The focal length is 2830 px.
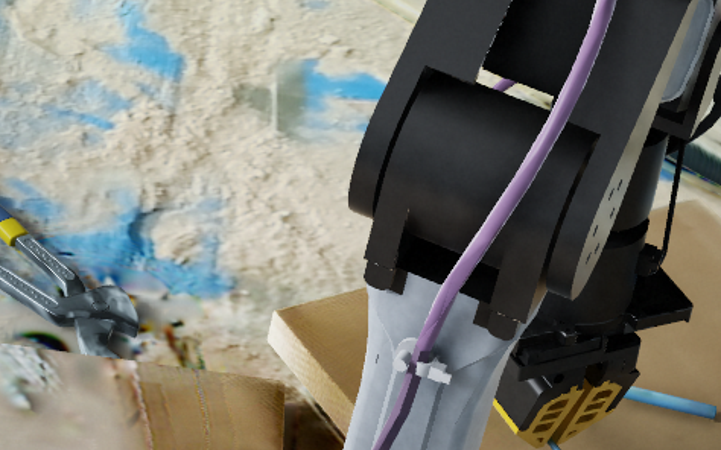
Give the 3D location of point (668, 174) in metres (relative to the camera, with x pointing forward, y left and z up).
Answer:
(1.772, -0.193, 0.032)

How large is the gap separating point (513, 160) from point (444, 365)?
0.090 metres

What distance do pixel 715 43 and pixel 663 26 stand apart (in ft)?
0.747

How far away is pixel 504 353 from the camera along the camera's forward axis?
1.068 meters

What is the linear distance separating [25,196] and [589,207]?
0.672 m

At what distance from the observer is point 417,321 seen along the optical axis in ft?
3.500

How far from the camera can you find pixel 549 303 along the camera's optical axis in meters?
1.350

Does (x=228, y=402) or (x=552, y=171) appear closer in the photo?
(x=552, y=171)

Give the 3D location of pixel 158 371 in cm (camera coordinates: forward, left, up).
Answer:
(151.0, 10.8, -7.8)

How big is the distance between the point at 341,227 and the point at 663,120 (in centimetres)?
41.0

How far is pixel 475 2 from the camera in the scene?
3.431 feet

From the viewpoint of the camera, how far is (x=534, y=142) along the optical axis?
1027 mm

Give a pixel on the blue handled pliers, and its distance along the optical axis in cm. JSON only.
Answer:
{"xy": [93, 327], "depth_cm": 154.4}

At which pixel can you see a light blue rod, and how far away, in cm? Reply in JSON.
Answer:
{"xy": [635, 391], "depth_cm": 149.6}

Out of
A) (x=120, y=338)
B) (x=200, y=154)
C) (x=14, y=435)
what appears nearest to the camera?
(x=14, y=435)

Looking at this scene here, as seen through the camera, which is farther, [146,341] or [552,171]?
[146,341]

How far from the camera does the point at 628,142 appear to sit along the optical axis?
1.027 meters

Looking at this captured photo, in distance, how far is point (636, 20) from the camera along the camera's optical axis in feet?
3.409

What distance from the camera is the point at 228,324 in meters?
1.580
